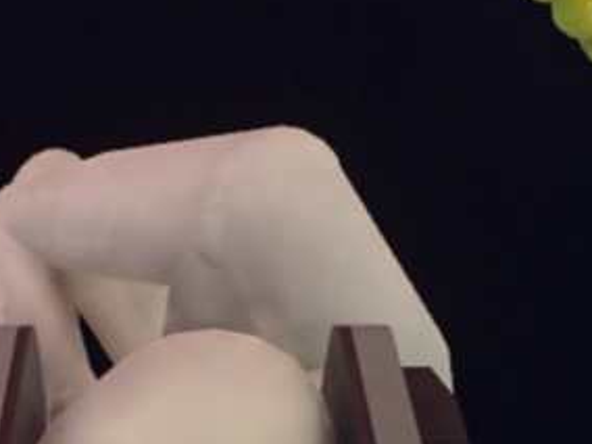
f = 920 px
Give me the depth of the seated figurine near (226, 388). The camera sees the seated figurine near (226, 388) at a depth of 10.4 centimeters.
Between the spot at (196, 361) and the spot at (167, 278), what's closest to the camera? Between the spot at (196, 361) and the spot at (167, 278), the one that comes first in depth is the spot at (196, 361).
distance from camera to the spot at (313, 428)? Along the camera's viewing axis, the spot at (313, 428) is 10.9 centimeters out.
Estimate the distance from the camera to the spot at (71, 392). Looking through the camera, the spot at (71, 392) is about 11.7 centimeters away.
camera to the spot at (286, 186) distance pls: The spot at (286, 186) is at a depth of 15.0 centimeters.
